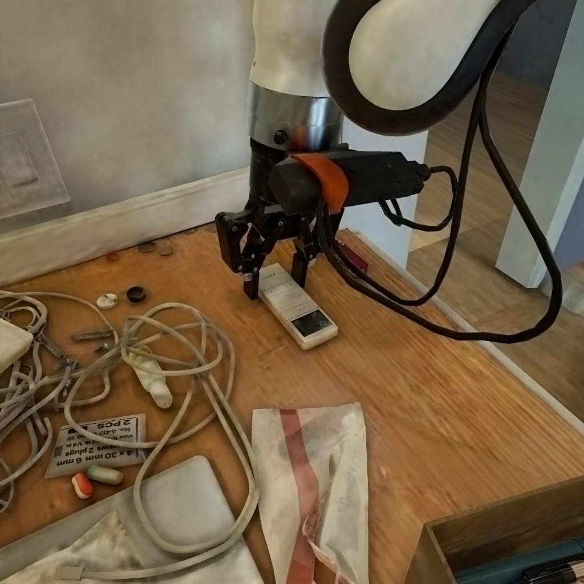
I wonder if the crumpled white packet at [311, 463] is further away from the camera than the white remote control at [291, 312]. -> no
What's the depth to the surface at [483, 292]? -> 166.6 centimetres
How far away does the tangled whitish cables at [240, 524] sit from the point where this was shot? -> 35.8 centimetres
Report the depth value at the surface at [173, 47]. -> 55.1 centimetres
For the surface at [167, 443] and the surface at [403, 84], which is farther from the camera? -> the surface at [167, 443]
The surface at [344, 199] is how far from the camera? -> 39.5 centimetres
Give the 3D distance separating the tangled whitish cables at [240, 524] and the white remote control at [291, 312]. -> 22.8 centimetres
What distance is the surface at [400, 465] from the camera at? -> 40.9 centimetres
